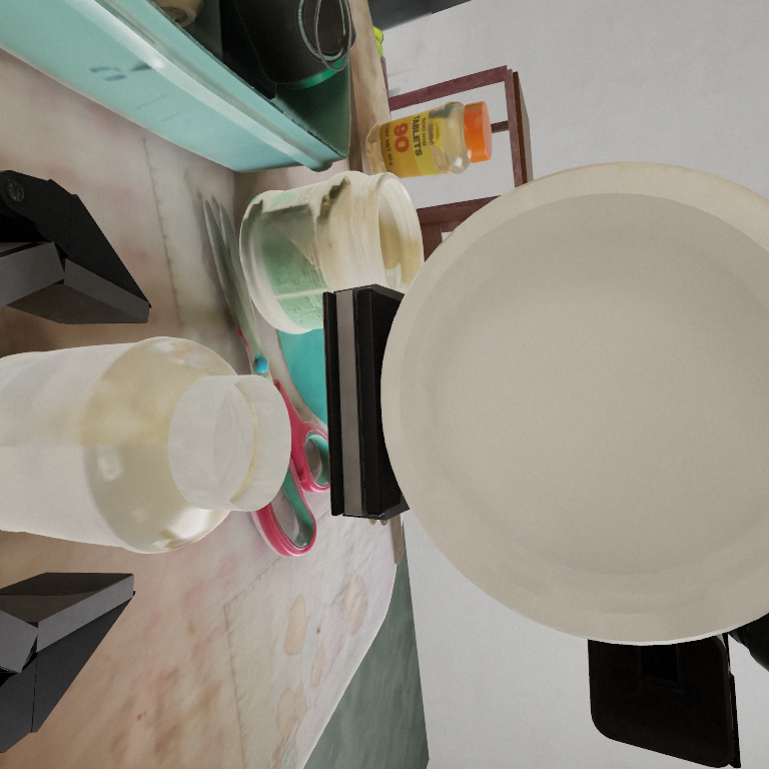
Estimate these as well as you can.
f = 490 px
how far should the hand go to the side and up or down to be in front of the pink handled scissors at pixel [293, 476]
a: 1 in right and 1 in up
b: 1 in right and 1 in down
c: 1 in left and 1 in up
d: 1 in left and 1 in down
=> b: 1 in right and 1 in down
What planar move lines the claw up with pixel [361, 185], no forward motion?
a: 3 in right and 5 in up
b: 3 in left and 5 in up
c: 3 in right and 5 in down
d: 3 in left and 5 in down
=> a: 3 in right and 5 in up
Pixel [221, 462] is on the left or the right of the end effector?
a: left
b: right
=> b: right
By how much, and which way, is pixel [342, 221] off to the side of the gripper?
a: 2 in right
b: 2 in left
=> a: 2 in right
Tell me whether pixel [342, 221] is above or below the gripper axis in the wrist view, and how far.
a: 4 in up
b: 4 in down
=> a: 4 in up
